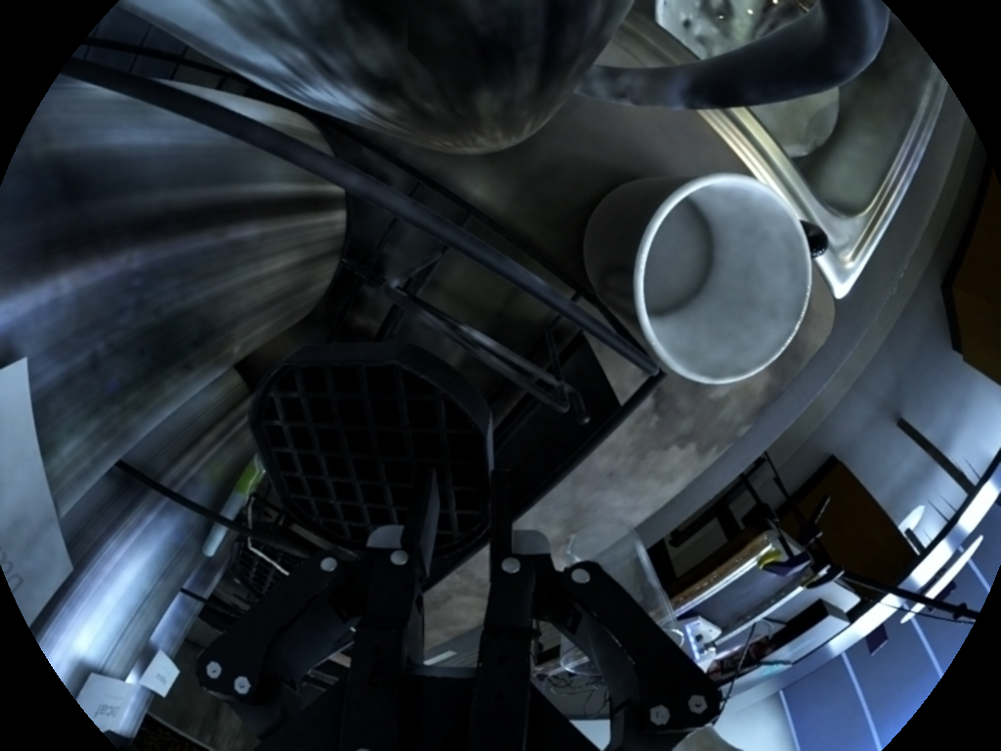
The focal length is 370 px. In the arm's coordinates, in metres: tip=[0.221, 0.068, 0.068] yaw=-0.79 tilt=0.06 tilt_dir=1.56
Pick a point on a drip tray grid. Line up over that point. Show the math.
Drip tray grid: at (447, 428)
Spot straight below the gripper: (470, 456)
Offset right in the image ~ -0.006 m
Offset up in the image ~ 0.023 m
Image right, in the arm's axes = (cos(yaw), sin(yaw)) = (cos(-0.79), sin(-0.79)) = (0.704, -0.710)
Image up, in the arm's axes = (-sin(yaw), cos(yaw)) = (0.710, 0.704)
Move = offset right * image right + offset up * image up = -0.006 * (0.704, -0.710) + 0.023 * (0.710, 0.704) = (0.012, 0.020) m
New position = tip + move = (0.221, 0.068) + (0.012, 0.020) = (0.233, 0.088) m
Length of the move = sqrt(0.012**2 + 0.020**2) = 0.023 m
Already lined up (within 0.02 m)? 0.023 >= 0.02, so no
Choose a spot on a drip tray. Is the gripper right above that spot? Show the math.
Drip tray: at (448, 382)
Spot straight below the gripper: (470, 456)
Offset right in the image ~ -0.004 m
Offset up in the image ~ 0.041 m
Image right, in the arm's axes = (cos(yaw), sin(yaw)) = (cos(-0.79), sin(-0.79)) = (0.704, -0.710)
Image up, in the arm's axes = (-sin(yaw), cos(yaw)) = (0.710, 0.704)
Move = offset right * image right + offset up * image up = -0.004 * (0.704, -0.710) + 0.041 * (0.710, 0.704) = (0.026, 0.032) m
New position = tip + move = (0.221, 0.068) + (0.026, 0.032) = (0.247, 0.100) m
Length of the move = sqrt(0.026**2 + 0.032**2) = 0.041 m
Lined up (within 0.02 m)? 0.041 >= 0.02, so no
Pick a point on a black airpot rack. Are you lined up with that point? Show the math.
Black airpot rack: at (564, 428)
Spot straight below the gripper: (470, 456)
Offset right in the image ~ 0.043 m
Offset up in the image ~ -0.001 m
Image right, in the arm's axes = (cos(yaw), sin(yaw)) = (cos(-0.79), sin(-0.79)) = (0.704, -0.710)
Image up, in the arm's axes = (-sin(yaw), cos(yaw)) = (0.710, 0.704)
Move = offset right * image right + offset up * image up = 0.043 * (0.704, -0.710) + (-0.001) * (0.710, 0.704) = (0.030, -0.031) m
New position = tip + move = (0.221, 0.068) + (0.030, -0.031) = (0.251, 0.037) m
Length of the move = sqrt(0.030**2 + (-0.031)**2) = 0.043 m
Lined up (within 0.02 m)? 0.043 >= 0.02, so no
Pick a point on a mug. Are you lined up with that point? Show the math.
Mug: at (718, 281)
Spot straight below the gripper: (470, 456)
Offset right in the image ~ 0.137 m
Offset up in the image ~ 0.067 m
Image right, in the arm's axes = (cos(yaw), sin(yaw)) = (cos(-0.79), sin(-0.79)) = (0.704, -0.710)
Image up, in the arm's axes = (-sin(yaw), cos(yaw)) = (0.710, 0.704)
Move = offset right * image right + offset up * image up = 0.137 * (0.704, -0.710) + 0.067 * (0.710, 0.704) = (0.144, -0.050) m
New position = tip + move = (0.221, 0.068) + (0.144, -0.050) = (0.365, 0.018) m
Length of the move = sqrt(0.144**2 + (-0.050)**2) = 0.152 m
Lined up (within 0.02 m)? 0.152 >= 0.02, so no
